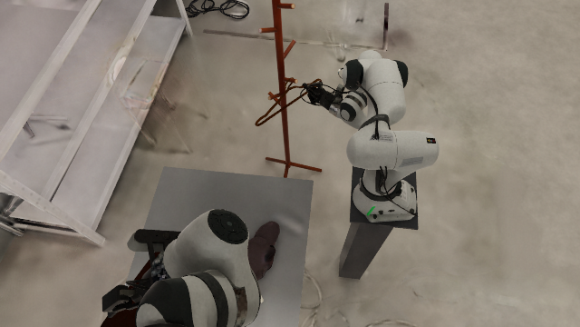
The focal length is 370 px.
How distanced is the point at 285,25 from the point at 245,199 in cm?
218.0

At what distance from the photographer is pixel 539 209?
2.46 meters

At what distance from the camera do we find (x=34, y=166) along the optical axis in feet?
6.42

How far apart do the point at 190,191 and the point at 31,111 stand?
82.0 centimetres

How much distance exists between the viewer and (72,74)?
89.40 inches

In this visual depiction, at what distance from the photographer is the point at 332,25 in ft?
11.04

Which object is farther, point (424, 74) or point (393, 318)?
point (424, 74)

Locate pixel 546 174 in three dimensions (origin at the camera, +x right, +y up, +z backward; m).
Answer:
(1.808, -0.080, -2.585)

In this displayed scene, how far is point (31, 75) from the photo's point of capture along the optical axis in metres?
1.75

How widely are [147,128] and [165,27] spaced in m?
0.92

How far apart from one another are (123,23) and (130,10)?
0.13m

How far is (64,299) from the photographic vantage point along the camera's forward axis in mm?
2266

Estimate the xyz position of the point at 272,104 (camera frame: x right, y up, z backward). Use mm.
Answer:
(-142, 477, -2951)

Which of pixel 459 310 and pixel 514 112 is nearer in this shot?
pixel 459 310

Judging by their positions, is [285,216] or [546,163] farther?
[546,163]

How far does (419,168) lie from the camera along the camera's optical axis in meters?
1.03

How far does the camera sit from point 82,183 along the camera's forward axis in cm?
243.5

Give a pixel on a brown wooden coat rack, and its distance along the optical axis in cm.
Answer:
(277, 5), 134.3 cm
